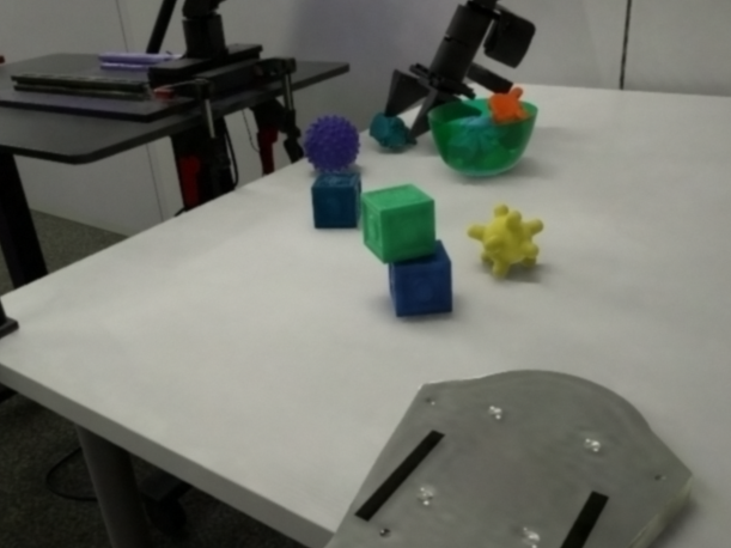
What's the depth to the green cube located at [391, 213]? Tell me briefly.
65.6 centimetres.
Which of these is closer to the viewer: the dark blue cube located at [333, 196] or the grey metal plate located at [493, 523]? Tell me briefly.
It looks like the grey metal plate is nearer.
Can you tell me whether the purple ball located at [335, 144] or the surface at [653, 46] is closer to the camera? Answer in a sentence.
It looks like the purple ball located at [335, 144] is nearer.
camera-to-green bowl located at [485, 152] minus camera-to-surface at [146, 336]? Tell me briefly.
The green bowl located at [485, 152] is farther by 30.3 centimetres.
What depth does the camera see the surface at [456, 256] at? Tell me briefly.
The depth is 80.8 centimetres.
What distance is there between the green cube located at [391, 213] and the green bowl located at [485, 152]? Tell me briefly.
Around 37.8 centimetres.
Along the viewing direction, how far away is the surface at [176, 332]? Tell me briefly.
Looks like 69.3 centimetres.
